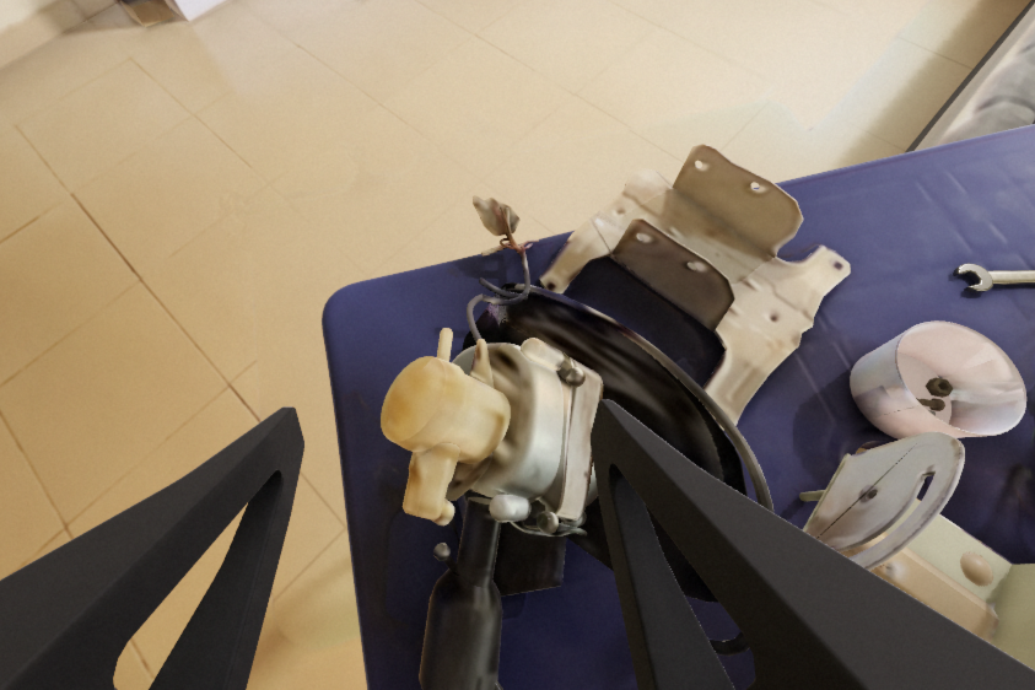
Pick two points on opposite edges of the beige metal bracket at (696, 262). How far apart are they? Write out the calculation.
True size ≈ 15.5 cm
Edge pixels: (611, 201), (801, 337)
Size in pixels = sqrt((801 - 611)^2 + (337 - 201)^2) = 234 px
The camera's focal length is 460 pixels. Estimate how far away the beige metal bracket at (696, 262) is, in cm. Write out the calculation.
Distance = focal length * true size / size in pixels = 460 * 15.5 / 234 = 30.5 cm
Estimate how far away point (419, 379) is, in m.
0.174
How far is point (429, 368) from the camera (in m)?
0.175
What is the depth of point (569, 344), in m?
0.276
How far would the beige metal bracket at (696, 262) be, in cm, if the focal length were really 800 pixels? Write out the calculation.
Distance = focal length * true size / size in pixels = 800 * 15.5 / 234 = 53.0 cm
